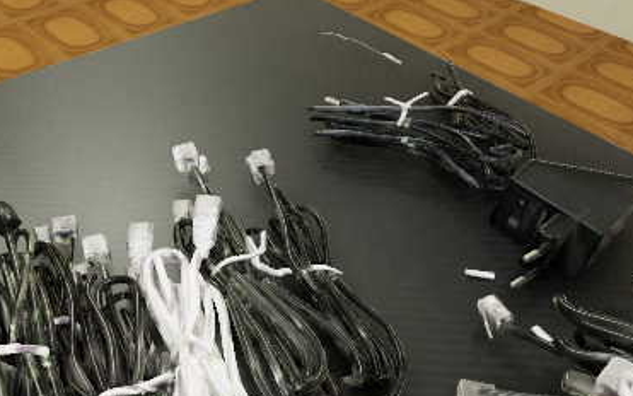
(1) what is distance of the black power adapter seen at column 577, row 224 to the camera
Give it in cm.
Solution: 33.6
(2) Please compare the spot at pixel column 173, row 33 and the black tied cable seen at column 99, row 345 and say which is nearer to the camera.
Solution: black tied cable seen at column 99, row 345
(3) Out of the spot at pixel column 425, row 46 and the spot at pixel column 106, row 74, which is closer in?
Solution: spot at pixel column 106, row 74
(4) hey which is further back, the spot at pixel column 227, row 31 or the spot at pixel column 162, row 11
Solution: spot at pixel column 162, row 11
(5) Of the spot at pixel column 67, row 28 and the spot at pixel column 338, row 98, which lies nearer to the camera?
Solution: spot at pixel column 338, row 98
(6) Give the 3D distance separating the black tied cable seen at column 99, row 345 and the black power adapter seen at column 577, row 224. Give it in cm.
Solution: 21.4
